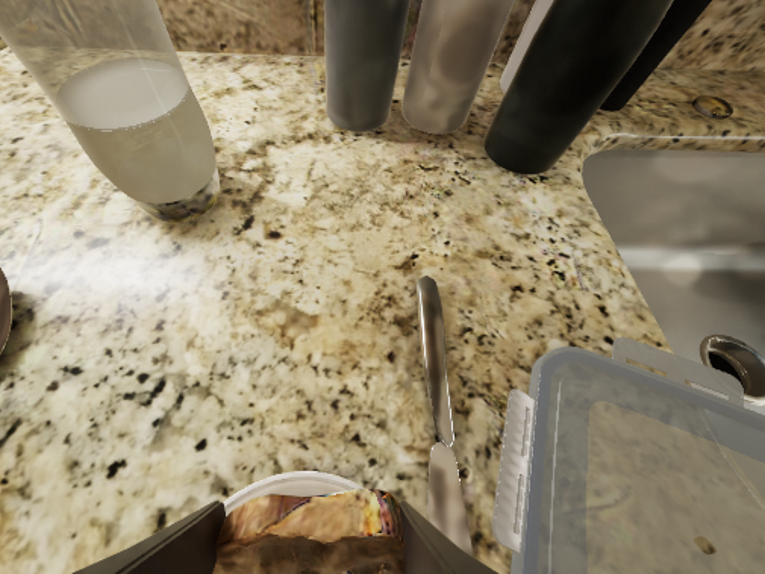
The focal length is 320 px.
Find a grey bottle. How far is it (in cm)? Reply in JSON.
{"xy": [359, 106], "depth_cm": 30.5}
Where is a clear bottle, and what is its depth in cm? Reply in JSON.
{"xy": [85, 50], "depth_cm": 15.1}
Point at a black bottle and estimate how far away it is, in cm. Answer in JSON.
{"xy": [596, 41], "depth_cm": 21.0}
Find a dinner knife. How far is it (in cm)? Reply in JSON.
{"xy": [429, 305], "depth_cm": 22.5}
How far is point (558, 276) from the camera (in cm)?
25.2
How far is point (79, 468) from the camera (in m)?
0.18
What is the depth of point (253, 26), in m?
0.38
